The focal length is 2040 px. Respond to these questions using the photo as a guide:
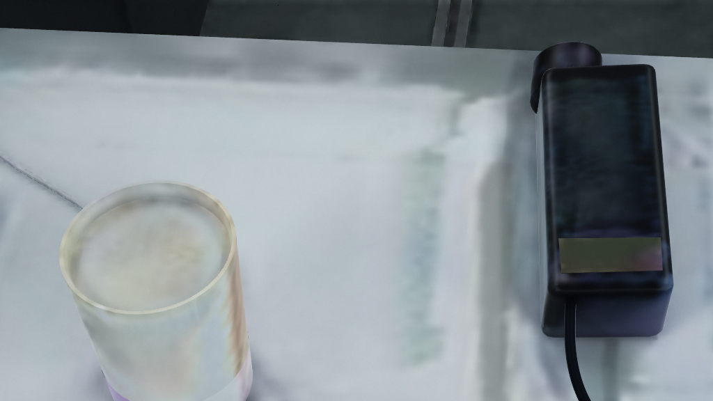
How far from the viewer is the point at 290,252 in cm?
76.6

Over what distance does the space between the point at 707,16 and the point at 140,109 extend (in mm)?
998

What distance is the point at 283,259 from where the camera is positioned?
0.764m

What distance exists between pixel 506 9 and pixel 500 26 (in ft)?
0.073

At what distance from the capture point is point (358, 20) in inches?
69.62

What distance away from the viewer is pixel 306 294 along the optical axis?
0.751 m

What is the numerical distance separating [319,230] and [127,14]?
0.789m

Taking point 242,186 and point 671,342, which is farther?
point 242,186

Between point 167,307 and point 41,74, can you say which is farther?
point 41,74

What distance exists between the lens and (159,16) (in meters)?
1.624

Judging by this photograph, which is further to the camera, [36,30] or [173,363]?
[36,30]

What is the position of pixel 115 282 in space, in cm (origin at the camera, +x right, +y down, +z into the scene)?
(-7.9, 2.7, 66.8)

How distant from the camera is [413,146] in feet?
2.615

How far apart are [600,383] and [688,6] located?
1076mm

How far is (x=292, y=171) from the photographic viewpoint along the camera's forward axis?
0.793 metres

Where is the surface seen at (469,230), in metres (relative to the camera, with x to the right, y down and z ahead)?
(0.042, 0.011, 0.766)

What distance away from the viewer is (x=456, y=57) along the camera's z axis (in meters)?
0.828
